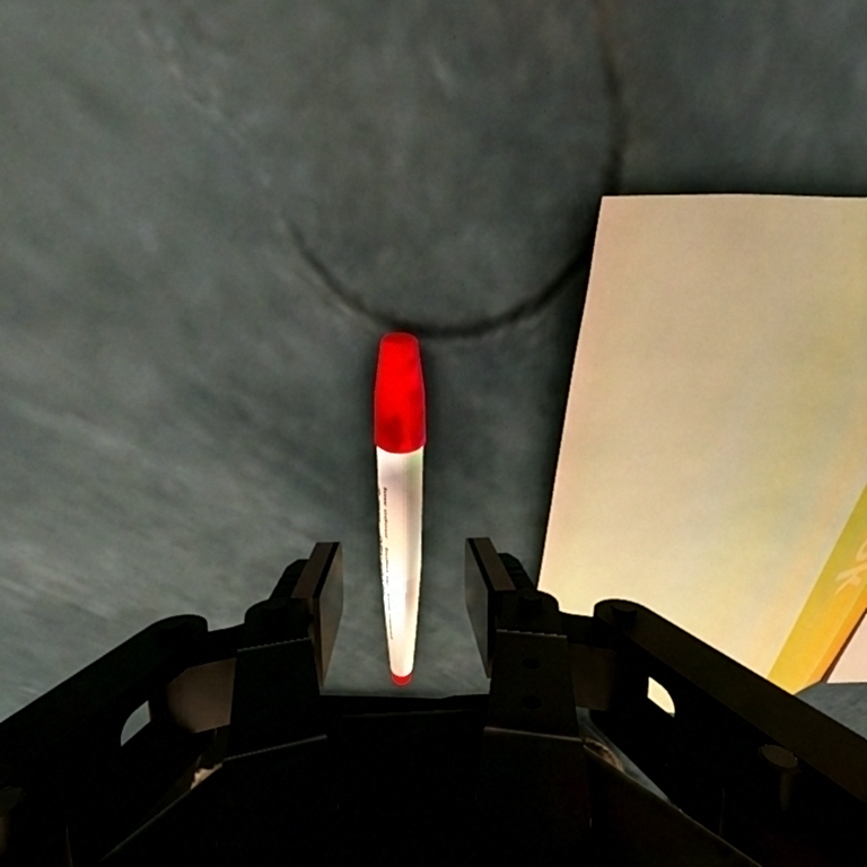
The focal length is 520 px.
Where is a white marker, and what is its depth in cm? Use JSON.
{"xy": [394, 496], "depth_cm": 15.8}
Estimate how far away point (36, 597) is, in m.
0.187
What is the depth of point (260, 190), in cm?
12.7
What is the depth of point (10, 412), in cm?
15.1
